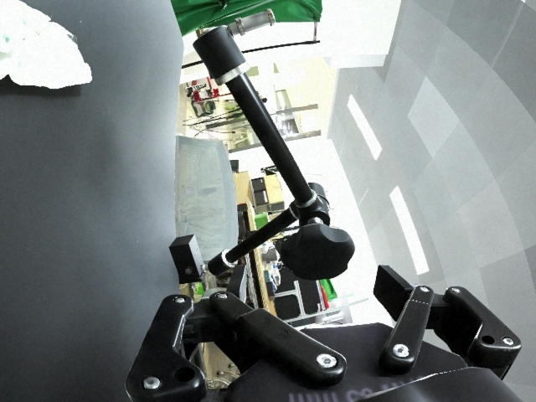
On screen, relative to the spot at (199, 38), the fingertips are lower.
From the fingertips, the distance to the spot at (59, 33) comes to 30.9 centimeters.
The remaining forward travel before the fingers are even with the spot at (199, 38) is 2.3 centimeters.
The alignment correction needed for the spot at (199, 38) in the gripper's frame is 8.2 centimeters to the left and 17.2 centimeters up.
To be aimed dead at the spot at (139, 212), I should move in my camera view up.
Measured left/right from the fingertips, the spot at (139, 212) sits 19.9 centimeters to the left.
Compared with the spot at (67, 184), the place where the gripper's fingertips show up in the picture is lower.
